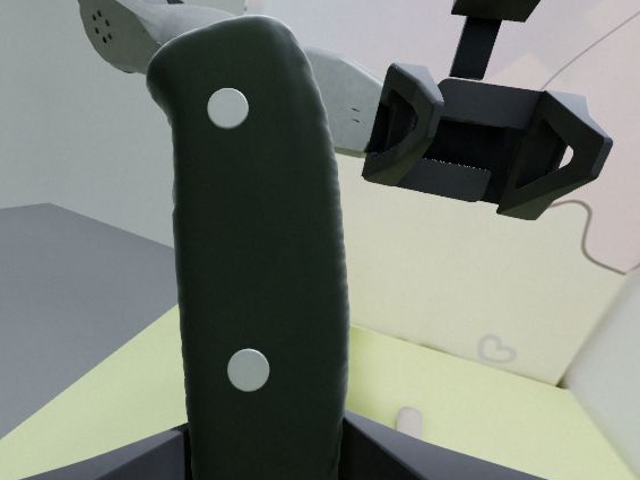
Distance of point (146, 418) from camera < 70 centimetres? Yes
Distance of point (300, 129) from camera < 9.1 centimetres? Yes
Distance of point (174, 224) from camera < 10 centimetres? Yes
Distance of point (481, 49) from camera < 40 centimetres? Yes
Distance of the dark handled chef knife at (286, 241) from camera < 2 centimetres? No
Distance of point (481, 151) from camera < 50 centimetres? Yes
